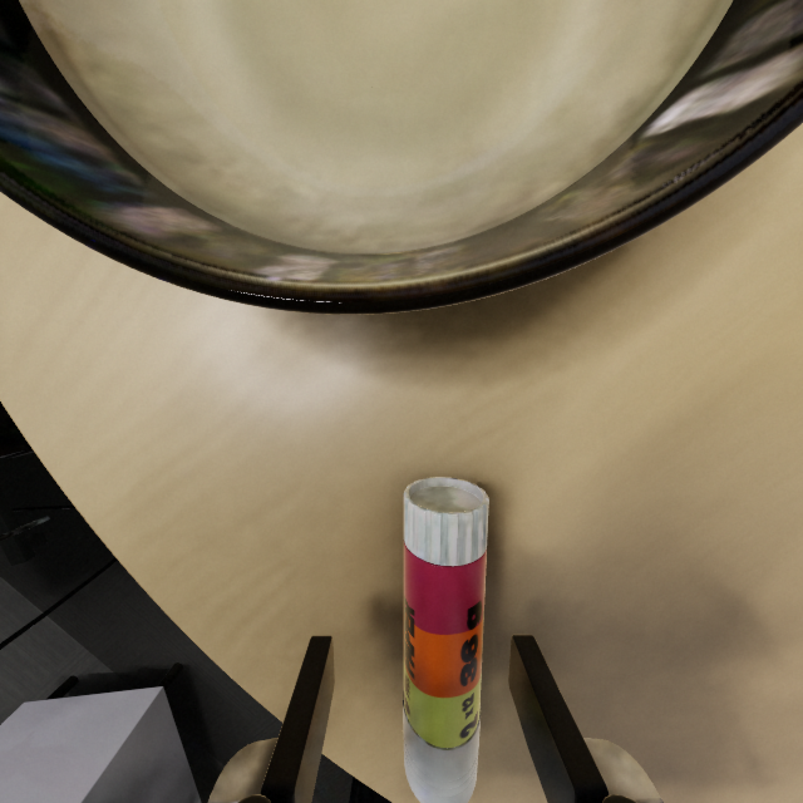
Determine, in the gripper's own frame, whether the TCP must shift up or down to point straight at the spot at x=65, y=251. Up.
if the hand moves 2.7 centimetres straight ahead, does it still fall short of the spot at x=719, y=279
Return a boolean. False
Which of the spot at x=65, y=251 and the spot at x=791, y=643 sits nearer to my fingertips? The spot at x=791, y=643.
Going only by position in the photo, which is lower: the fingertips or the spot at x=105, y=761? The spot at x=105, y=761.
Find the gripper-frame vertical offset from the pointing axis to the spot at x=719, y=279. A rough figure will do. 13 centimetres up.
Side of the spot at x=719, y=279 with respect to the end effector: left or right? Right.
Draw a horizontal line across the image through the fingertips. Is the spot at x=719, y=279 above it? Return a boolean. True.
